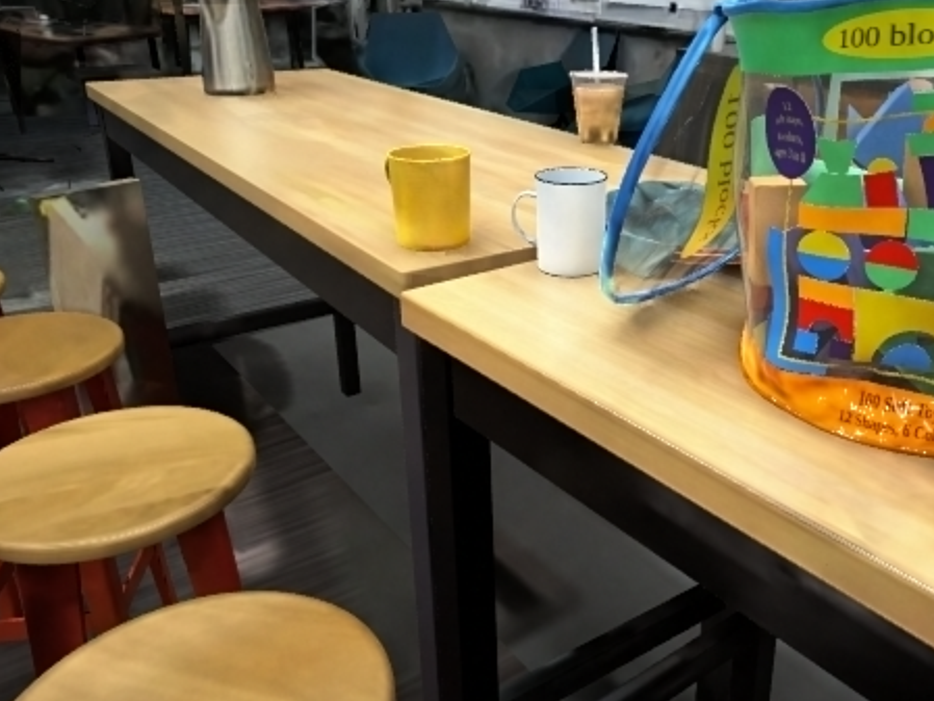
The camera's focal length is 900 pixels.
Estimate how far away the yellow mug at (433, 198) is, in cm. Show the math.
Real span ≈ 8.1 cm
Edges: (393, 198), (469, 198)
Span in pixels = 469 - 393 = 76 px
Distance from the camera = focal length · real span / span in pixels = 900 · 8.1 / 76 = 95.9 cm
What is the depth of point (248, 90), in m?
1.980
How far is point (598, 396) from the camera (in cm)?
67.0
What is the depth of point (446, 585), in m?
0.974
